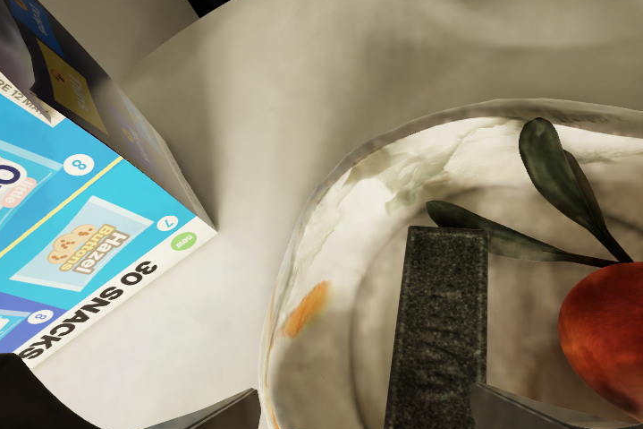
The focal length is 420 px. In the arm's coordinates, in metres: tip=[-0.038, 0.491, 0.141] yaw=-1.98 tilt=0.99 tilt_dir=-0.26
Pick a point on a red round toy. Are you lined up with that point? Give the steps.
Red round toy: pixel (610, 304)
Spot straight below the gripper: (397, 407)
Offset right in the picture: about 0.105 m
Offset up in the picture: about 0.038 m
Picture right, in the arm's axes = (cos(yaw), sin(yaw)) = (cos(-1.98), sin(-1.98)) = (-0.398, -0.917)
Picture up, in the arm's axes = (-sin(yaw), cos(yaw)) = (0.917, -0.398)
Move = offset right * picture right + offset up * picture up = 0.105 * (-0.398, -0.917) + 0.038 * (0.917, -0.398) = (-0.007, -0.111) m
New position = tip + move = (-0.038, 0.491) + (-0.007, -0.111) = (-0.045, 0.380) m
Distance to move = sqrt((-0.007)^2 + (-0.111)^2) = 0.111 m
Lined up (within 0.02 m)? 0.111 >= 0.02, so no
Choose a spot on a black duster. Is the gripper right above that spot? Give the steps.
Black duster: pixel (459, 299)
Spot straight below the gripper: (397, 407)
Offset right in the picture: about 0.040 m
Offset up in the picture: about 0.052 m
Picture right, in the arm's axes = (cos(yaw), sin(yaw)) = (cos(-1.98), sin(-1.98)) = (-0.398, -0.917)
Picture up, in the arm's axes = (-sin(yaw), cos(yaw)) = (0.917, -0.398)
Move = offset right * picture right + offset up * picture up = 0.040 * (-0.398, -0.917) + 0.052 * (0.917, -0.398) = (0.032, -0.057) m
New position = tip + move = (-0.038, 0.491) + (0.032, -0.057) = (-0.006, 0.434) m
Distance to move = sqrt(0.032^2 + (-0.057)^2) = 0.065 m
Lined up (within 0.02 m)? 0.065 >= 0.02, so no
